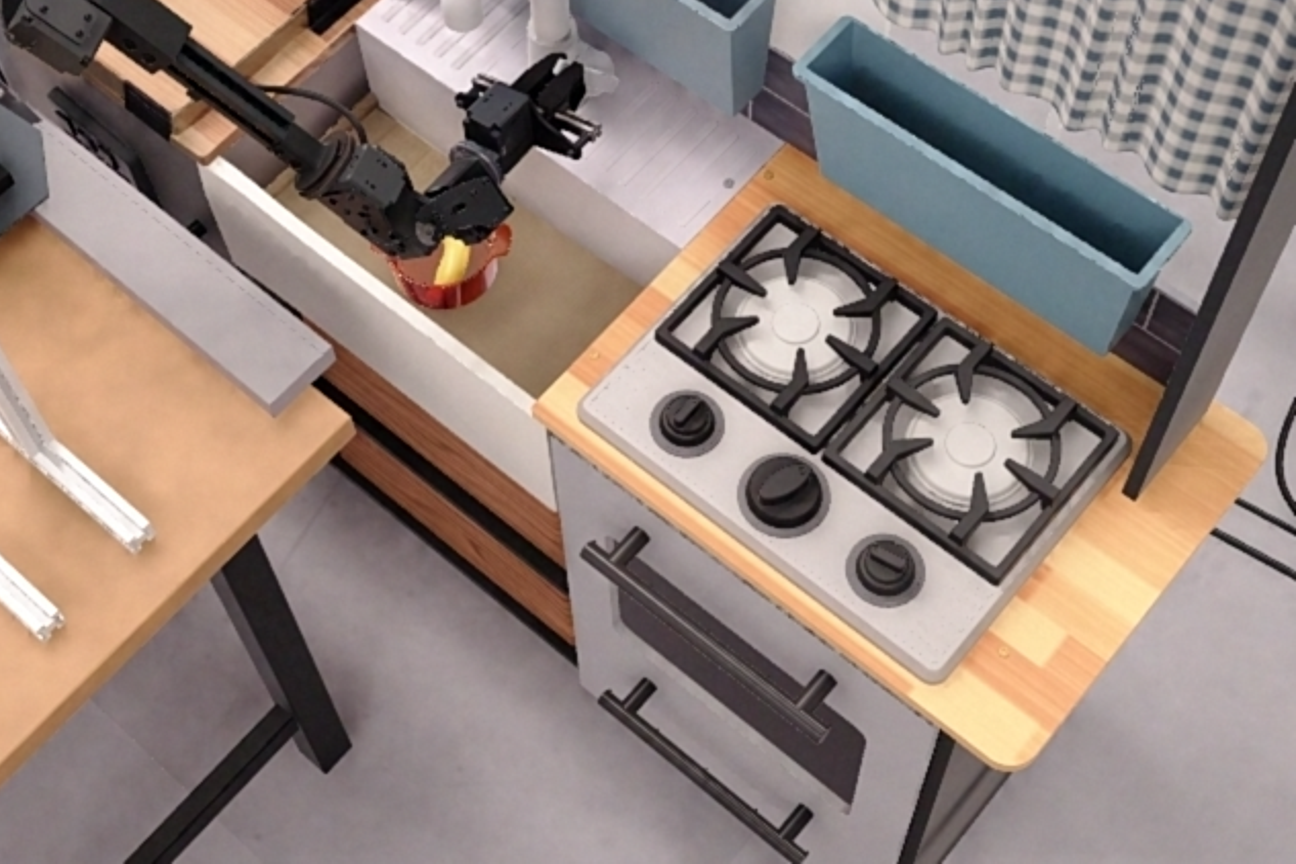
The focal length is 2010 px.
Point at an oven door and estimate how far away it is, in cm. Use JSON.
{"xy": [660, 670], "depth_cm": 155.8}
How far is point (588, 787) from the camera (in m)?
1.743
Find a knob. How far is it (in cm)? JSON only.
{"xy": [684, 430], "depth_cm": 129.5}
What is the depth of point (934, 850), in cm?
156.8
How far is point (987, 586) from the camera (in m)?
1.240
